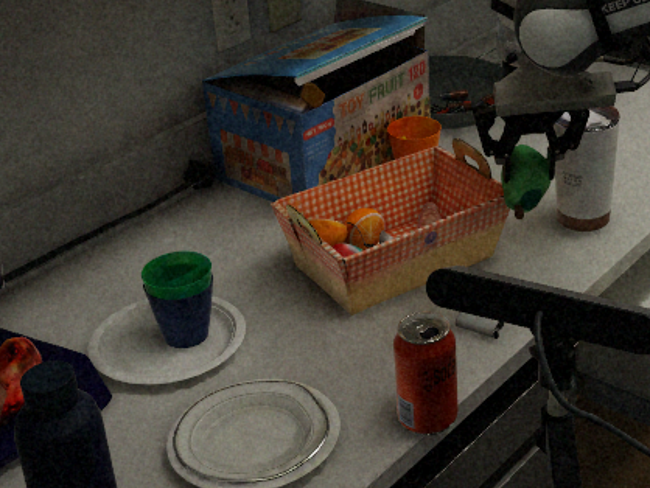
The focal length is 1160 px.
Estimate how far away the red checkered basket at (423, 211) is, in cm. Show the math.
Actual size ≈ 28.4 cm
Edge pixels: (296, 265), (497, 181)
Size in the image = √((497 − 296)² + (265 − 181)²) = 218 px
Distance = focal length × actual size / size in the image = 1160 × 28.4 / 218 = 151.1 cm
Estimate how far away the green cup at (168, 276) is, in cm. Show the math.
Actual size ≈ 7.8 cm
Edge pixels: (143, 280), (211, 270)
Size in the image = √((211 − 143)² + (280 − 270)²) = 69 px
Distance = focal length × actual size / size in the image = 1160 × 7.8 / 69 = 131.1 cm
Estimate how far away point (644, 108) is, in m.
1.96
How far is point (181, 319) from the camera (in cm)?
134.3
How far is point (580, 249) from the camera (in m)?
1.56
